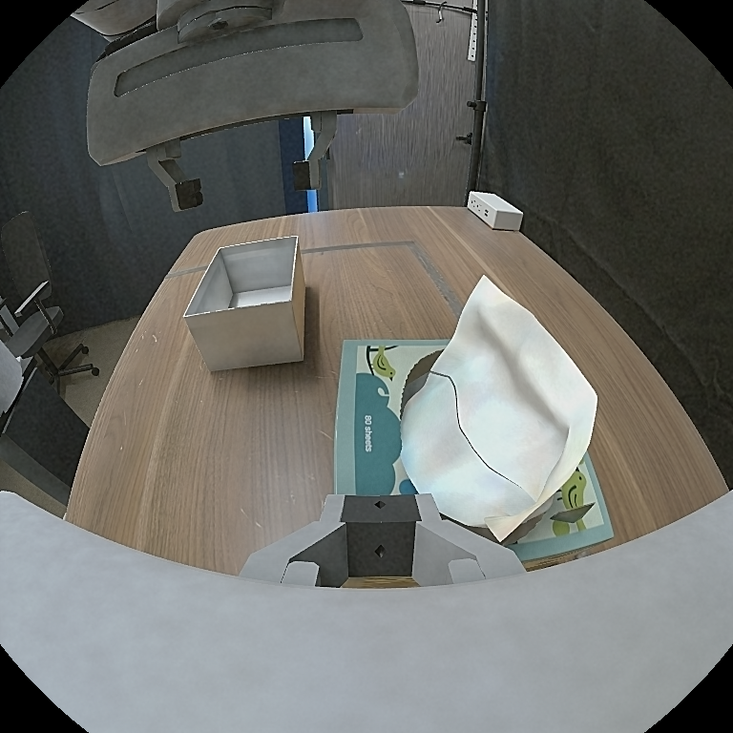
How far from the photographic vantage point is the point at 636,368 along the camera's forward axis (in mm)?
317

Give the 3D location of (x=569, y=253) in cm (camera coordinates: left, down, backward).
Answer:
(-36.7, -20.5, -46.7)

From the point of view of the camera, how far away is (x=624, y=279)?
351 millimetres

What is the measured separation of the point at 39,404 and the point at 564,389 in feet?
2.22

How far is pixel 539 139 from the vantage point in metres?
0.44

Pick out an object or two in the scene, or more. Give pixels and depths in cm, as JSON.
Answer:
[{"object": "white tissue", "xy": [505, 366], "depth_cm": 9.9}, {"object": "white power outlet box", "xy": [492, 217], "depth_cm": 58.6}]

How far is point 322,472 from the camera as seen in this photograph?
0.807 ft

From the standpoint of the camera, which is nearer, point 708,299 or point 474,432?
point 474,432

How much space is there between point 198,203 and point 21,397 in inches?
19.79

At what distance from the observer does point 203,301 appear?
1.047ft

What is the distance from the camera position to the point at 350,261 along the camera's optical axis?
19.21 inches

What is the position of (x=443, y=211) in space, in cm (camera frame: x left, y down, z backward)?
(-18.1, -36.5, -67.0)

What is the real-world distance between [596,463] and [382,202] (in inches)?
74.00

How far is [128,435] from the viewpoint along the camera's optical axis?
0.863ft

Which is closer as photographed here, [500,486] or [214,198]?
[500,486]

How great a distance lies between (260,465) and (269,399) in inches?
2.81

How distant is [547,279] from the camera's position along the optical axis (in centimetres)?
46.1

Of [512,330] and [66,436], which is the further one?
[66,436]
